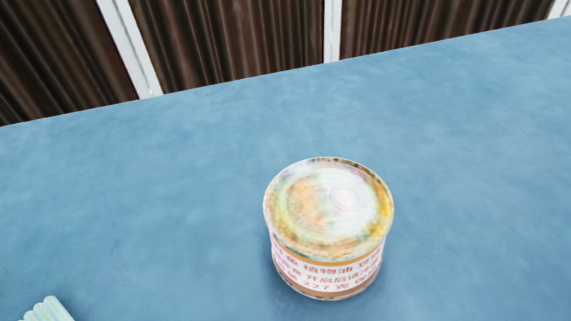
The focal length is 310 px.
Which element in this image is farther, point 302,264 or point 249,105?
point 249,105

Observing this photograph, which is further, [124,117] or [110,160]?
[124,117]

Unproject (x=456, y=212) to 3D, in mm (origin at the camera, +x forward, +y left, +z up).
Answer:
(255, -139, -42)

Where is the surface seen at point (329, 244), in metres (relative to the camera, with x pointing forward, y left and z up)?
(0.185, -0.026, -0.049)

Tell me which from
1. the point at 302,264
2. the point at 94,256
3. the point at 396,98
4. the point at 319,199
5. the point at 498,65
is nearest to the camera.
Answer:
the point at 302,264

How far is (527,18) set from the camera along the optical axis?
2.475ft

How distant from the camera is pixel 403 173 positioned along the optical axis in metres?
0.29

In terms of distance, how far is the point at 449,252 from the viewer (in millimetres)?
230

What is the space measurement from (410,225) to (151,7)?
29.45 inches

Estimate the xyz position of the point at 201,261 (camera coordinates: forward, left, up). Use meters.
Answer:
(0.241, 0.065, -0.077)

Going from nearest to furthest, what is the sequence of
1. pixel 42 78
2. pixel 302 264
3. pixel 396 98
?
pixel 302 264, pixel 396 98, pixel 42 78

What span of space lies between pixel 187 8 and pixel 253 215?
0.68m

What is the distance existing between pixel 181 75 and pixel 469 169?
0.76 meters

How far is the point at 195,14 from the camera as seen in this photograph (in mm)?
778

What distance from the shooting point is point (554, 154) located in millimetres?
294

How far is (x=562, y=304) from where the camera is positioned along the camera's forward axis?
0.20 metres

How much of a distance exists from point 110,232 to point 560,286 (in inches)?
13.21

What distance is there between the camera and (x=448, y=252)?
0.23 metres

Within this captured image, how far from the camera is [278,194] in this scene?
0.704 feet

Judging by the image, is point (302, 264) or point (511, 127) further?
point (511, 127)

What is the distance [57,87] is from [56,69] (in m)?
0.05

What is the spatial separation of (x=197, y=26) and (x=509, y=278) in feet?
2.65

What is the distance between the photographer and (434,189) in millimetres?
274
